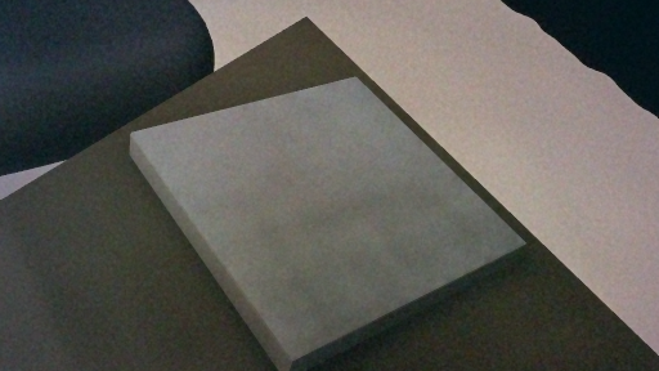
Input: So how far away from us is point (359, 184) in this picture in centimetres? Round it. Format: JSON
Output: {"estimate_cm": 27}
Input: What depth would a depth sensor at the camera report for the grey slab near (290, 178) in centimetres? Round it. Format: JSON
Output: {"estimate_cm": 27}
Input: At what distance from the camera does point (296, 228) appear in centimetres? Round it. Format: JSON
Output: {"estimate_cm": 25}
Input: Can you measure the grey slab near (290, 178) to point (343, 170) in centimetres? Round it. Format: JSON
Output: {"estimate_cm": 2}
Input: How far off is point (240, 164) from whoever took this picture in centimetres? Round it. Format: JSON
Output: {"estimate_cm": 27}
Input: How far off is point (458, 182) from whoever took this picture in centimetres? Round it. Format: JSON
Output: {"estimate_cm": 29}
